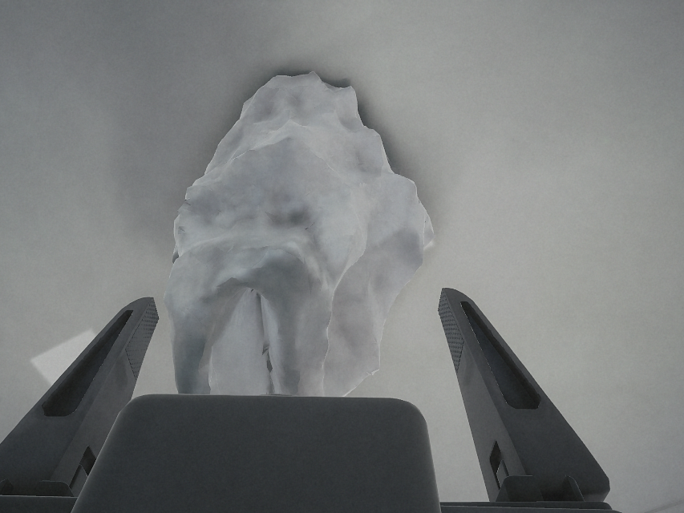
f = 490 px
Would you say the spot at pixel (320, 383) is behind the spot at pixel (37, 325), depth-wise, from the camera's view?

no

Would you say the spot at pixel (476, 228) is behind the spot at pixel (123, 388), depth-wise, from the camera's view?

yes

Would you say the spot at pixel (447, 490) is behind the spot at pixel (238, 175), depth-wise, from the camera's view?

yes

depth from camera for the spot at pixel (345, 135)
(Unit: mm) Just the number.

163

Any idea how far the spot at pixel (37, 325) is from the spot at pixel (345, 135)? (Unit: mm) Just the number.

166

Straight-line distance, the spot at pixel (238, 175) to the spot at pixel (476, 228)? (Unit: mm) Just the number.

112

